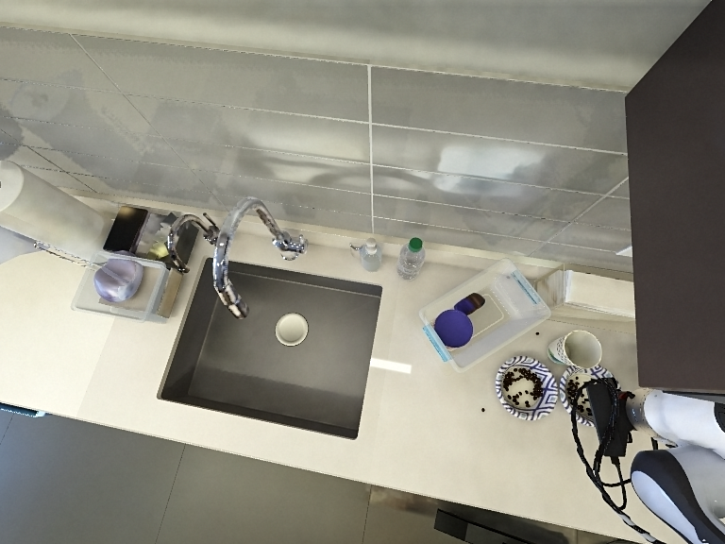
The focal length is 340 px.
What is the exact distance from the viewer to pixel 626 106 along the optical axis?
0.382 meters

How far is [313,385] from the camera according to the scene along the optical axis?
3.405 ft

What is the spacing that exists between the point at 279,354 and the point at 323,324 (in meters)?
0.165

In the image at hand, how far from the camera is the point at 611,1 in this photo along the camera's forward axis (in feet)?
1.025

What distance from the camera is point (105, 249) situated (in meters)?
0.923

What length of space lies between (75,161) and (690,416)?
131.4 centimetres

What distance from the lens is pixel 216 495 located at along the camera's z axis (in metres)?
1.579

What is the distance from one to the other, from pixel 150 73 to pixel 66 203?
55.8 centimetres

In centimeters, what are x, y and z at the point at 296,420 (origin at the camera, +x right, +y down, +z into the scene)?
(-19.1, 43.4, 98.2)

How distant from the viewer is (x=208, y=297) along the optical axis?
1074 mm

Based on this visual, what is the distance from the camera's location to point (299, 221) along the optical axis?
0.902 metres

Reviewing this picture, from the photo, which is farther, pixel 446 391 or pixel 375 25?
pixel 446 391

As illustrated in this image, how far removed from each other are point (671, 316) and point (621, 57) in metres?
0.279

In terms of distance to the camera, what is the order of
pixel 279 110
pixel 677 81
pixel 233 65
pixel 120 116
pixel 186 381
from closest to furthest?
1. pixel 677 81
2. pixel 233 65
3. pixel 279 110
4. pixel 120 116
5. pixel 186 381

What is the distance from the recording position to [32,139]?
0.733m

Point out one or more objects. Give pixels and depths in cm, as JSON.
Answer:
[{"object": "patterned bowl", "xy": [535, 414], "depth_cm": 81.6}, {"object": "soap bottle", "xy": [370, 256], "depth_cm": 87.4}, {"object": "clear plastic bin", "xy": [510, 300], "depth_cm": 89.0}, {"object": "black rectangular container", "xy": [126, 216], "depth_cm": 94.7}, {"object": "paper cup", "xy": [585, 357], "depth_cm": 81.9}]

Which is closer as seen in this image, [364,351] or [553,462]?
[553,462]

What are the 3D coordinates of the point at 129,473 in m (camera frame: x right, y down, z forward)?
(-1.119, 0.969, 1.619)
